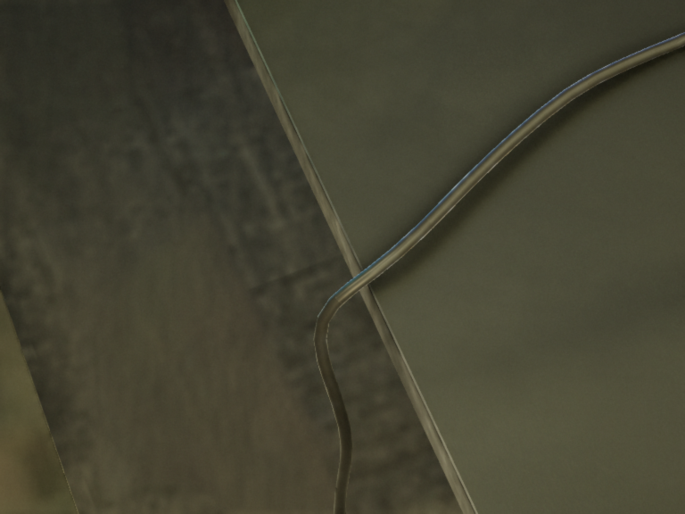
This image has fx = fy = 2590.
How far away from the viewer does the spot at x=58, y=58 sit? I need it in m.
Its depth is about 2.33 m.
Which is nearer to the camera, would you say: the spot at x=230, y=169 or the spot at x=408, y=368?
Looks like the spot at x=408, y=368.
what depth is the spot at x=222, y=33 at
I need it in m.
It's 2.33 m away.
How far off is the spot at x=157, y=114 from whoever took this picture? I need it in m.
Roughly 2.29 m from the viewpoint.
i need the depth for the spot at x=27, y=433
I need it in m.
Approximately 2.02 m.
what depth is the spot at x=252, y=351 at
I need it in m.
2.18 m, roughly.
